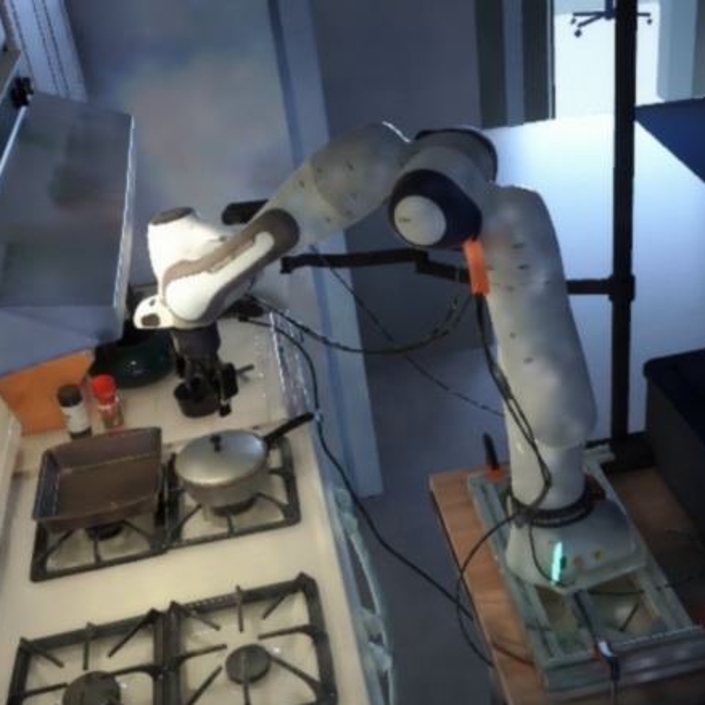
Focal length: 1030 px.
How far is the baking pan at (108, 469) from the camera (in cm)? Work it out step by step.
Actual size: about 21.6 cm
Edges: (35, 492), (160, 467)
Apparent size = sqrt((160 - 35)^2 + (492 - 467)^2) = 127 px
Distance = focal length * actual size / apparent size = 1030 * 21.6 / 127 = 175.2 cm
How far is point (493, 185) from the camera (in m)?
1.35
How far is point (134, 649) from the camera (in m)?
1.58
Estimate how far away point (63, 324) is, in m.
1.04
